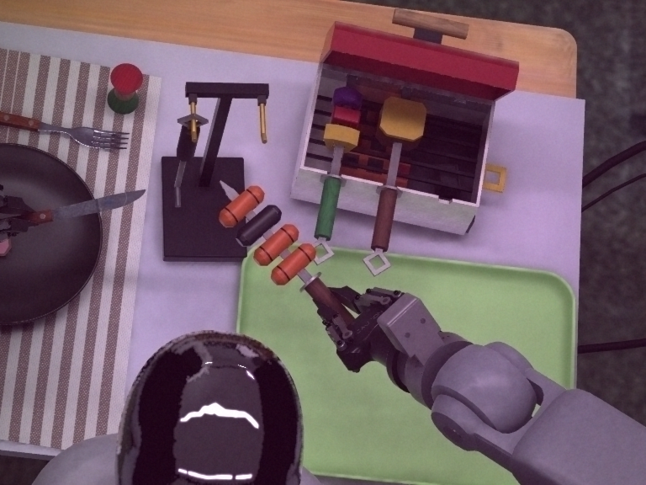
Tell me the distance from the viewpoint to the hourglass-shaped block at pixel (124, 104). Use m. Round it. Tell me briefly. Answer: 2.6 m or so.
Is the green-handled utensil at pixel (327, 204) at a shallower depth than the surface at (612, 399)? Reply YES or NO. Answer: YES
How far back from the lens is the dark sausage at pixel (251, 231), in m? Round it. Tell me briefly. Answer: Maybe 2.4 m.
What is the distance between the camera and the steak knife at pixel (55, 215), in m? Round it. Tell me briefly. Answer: Its depth is about 2.4 m.
